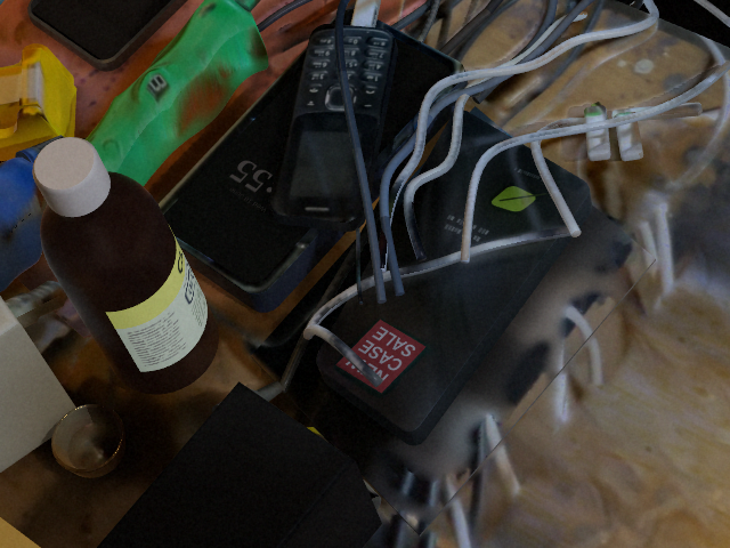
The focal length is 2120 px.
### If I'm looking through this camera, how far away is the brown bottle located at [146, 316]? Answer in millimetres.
956mm

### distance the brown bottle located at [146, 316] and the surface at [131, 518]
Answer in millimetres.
98mm

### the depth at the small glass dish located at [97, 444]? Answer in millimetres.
1012mm

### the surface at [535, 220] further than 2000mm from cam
No

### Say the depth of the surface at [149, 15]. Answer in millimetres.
1137mm

